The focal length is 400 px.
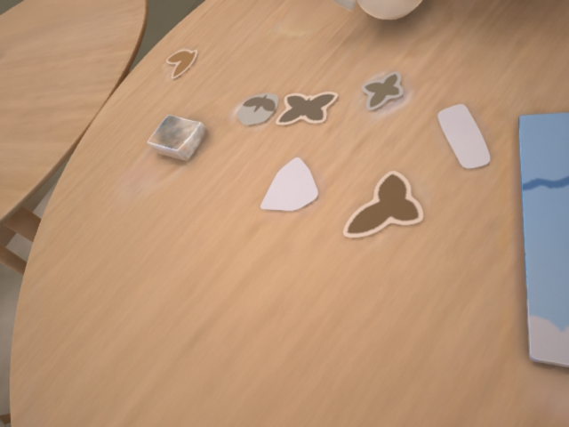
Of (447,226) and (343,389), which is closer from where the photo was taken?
(343,389)

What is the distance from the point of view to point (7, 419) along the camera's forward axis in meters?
1.153

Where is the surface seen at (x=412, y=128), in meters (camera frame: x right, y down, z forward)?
(0.124, -0.082, 0.391)

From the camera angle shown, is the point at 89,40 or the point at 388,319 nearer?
the point at 388,319

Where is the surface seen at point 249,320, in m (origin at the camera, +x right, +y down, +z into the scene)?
(-0.031, 0.095, 0.357)

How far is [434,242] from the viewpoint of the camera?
0.326 meters

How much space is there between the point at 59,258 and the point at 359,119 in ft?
1.317

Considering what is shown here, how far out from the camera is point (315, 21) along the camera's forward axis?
0.542 m

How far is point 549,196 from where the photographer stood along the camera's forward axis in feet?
0.995

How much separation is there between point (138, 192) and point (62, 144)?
0.235m

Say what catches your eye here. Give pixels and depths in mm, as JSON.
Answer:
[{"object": "dark brown sticker", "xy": [397, 202], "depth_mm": 354}, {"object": "dark grey sticker", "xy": [313, 107], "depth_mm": 457}, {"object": "small grey box", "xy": [167, 139], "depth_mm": 504}, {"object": "grey green sticker", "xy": [384, 90], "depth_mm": 427}, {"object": "white sticker", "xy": [467, 145], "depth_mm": 355}]

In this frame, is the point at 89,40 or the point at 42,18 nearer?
the point at 89,40

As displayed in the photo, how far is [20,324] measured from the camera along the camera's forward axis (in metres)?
0.472

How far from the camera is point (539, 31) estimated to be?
389 mm

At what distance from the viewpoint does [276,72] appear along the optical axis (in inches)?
20.47

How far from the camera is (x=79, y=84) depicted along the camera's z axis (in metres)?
0.734

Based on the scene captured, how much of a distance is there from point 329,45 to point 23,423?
0.533 m

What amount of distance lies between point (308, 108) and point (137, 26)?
0.487 meters
